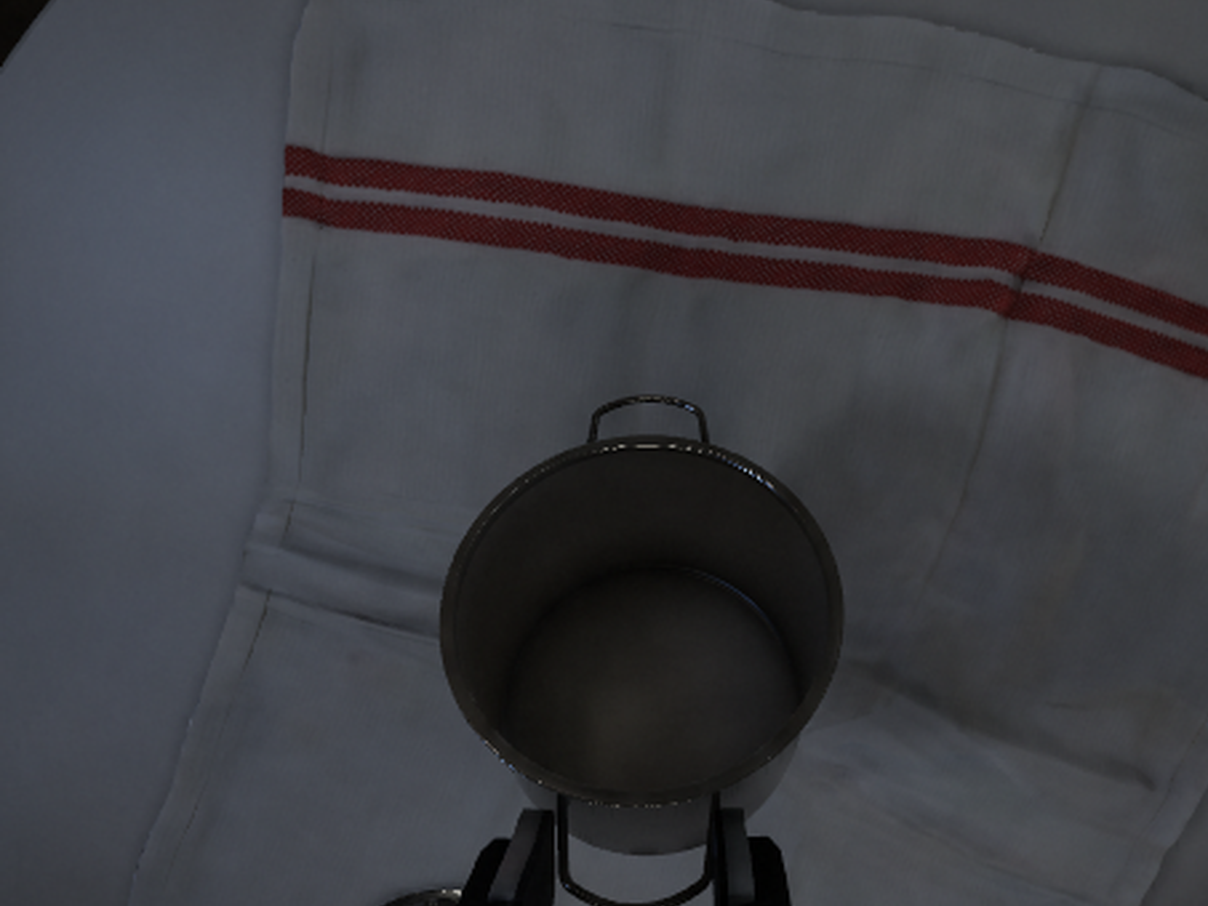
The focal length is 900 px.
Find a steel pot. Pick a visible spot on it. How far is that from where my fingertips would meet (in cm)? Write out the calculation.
Where the fingertips would meet: at (634, 844), depth ~ 19.9 cm
Steel pot: at (633, 552), depth ~ 28.8 cm
Forward = object depth - fingertip depth = 28.8 - 19.9 = 8.9 cm
Right of the fingertips ~ -0.5 cm
Down from the fingertips ~ -5.5 cm
Straight-line distance = sqrt(forward**2 + right**2 + down**2) = sqrt(8.9**2 + (-0.5)**2 + (-5.5)**2) = 10.5 cm
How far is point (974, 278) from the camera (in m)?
0.310
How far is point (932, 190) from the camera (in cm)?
30.3
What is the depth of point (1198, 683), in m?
0.351
